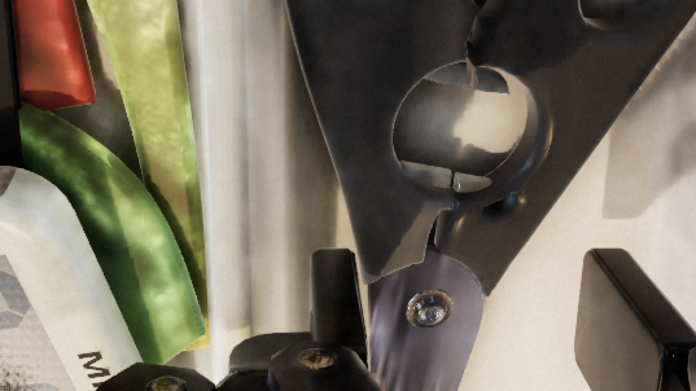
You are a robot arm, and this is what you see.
How much distance lies between the surface at (432, 291) and the black handled scissors @ (423, 337), point to point? -> 11 mm
Pick the nearer of the surface at (42, 135) and the surface at (358, 363). -> the surface at (358, 363)
How far is the black handled scissors @ (423, 337) from me, looking through this camera? -> 194 mm
How far does the surface at (26, 105) lie from the point of view of this shot? -> 170 mm
How far apart, point to point, are the surface at (358, 363) and the surface at (114, 124)? -> 79 mm
